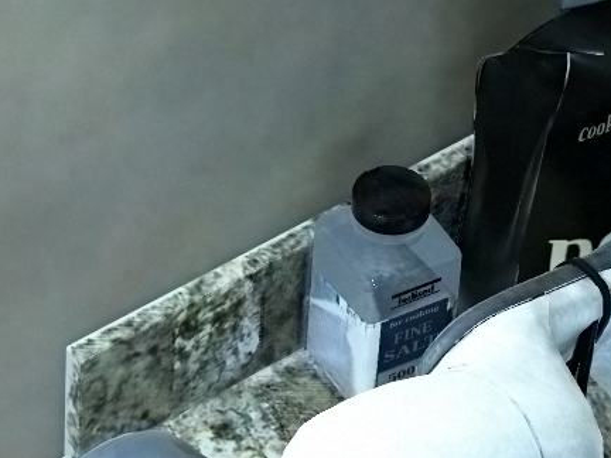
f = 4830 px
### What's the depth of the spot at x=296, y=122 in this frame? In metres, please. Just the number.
3.20

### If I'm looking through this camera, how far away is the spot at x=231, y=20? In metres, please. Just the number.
3.08

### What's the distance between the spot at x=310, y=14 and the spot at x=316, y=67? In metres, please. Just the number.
0.05

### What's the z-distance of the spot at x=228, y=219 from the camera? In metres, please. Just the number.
3.21

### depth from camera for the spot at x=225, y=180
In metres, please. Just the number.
3.18

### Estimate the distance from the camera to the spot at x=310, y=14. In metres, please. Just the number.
3.13

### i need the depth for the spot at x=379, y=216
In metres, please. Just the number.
3.19

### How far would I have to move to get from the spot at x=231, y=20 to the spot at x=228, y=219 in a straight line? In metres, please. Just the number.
0.18

